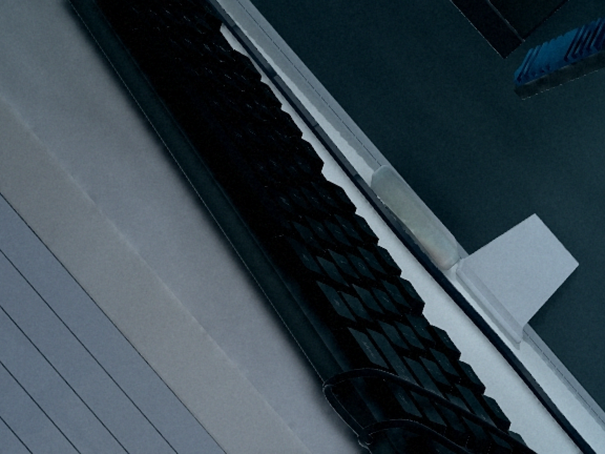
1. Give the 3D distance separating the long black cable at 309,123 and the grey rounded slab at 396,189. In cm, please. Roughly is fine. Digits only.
7
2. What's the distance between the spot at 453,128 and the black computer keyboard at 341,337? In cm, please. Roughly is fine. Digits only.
49
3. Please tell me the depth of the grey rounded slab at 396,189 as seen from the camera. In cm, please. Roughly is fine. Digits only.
117
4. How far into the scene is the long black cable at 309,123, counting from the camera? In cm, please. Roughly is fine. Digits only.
114
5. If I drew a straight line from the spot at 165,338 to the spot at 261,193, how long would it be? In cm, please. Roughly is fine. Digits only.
15
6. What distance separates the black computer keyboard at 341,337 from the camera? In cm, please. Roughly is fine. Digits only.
77
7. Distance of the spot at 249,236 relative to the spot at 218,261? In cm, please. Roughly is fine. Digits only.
3
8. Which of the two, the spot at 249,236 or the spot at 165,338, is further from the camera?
spot at 249,236
